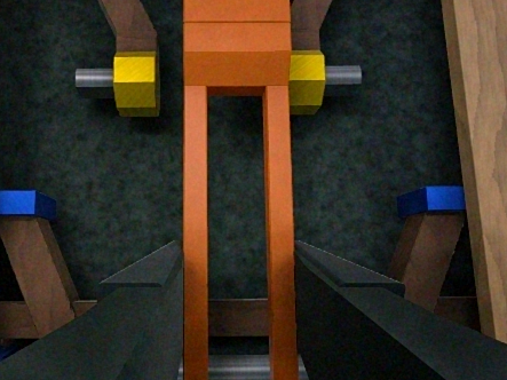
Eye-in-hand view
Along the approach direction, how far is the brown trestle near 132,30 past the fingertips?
approx. 3.7 cm
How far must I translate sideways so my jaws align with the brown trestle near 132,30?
left by 2.6 cm
